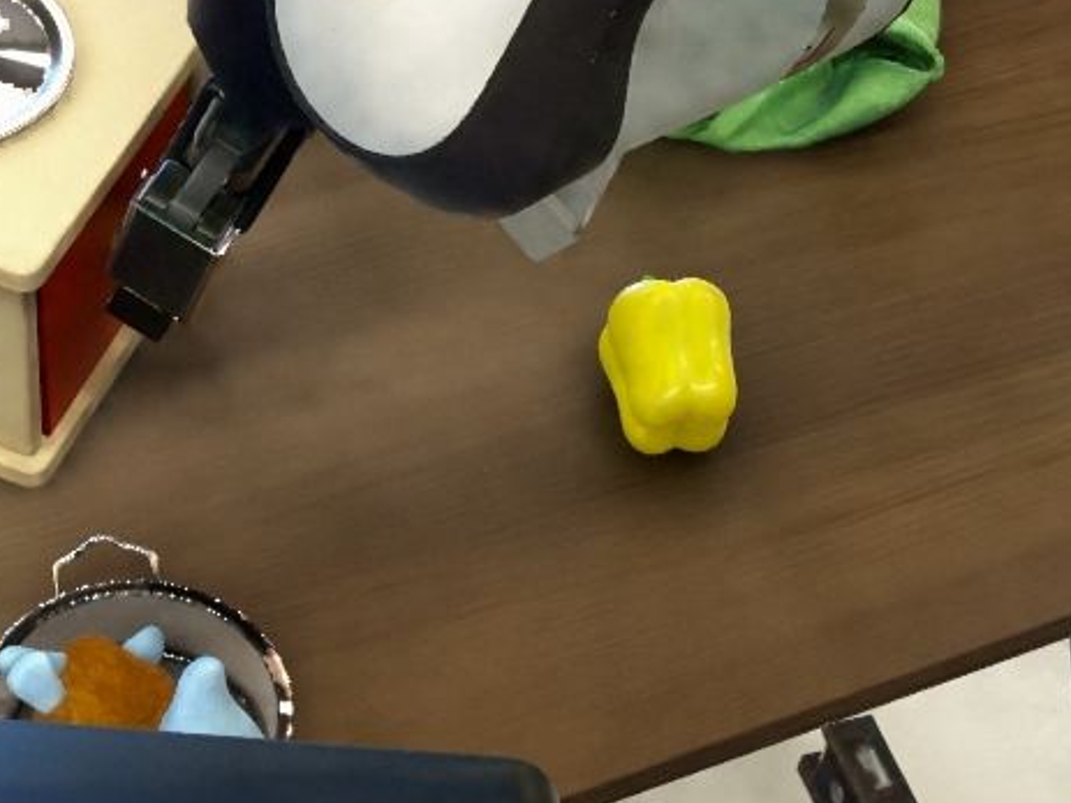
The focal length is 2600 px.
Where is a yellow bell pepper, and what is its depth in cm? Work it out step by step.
Pixel: (660, 362)
Edges: (662, 280), (671, 448)
Size in the image = sqrt((671 - 662)^2 + (448 - 280)^2) = 168 px
Real size ≈ 6.0 cm
Distance from the camera = focal length * real size / size in the image = 2600 * 6.0 / 168 = 92.9 cm
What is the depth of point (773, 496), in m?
0.930
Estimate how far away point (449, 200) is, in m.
0.604
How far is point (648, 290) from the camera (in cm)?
92.3
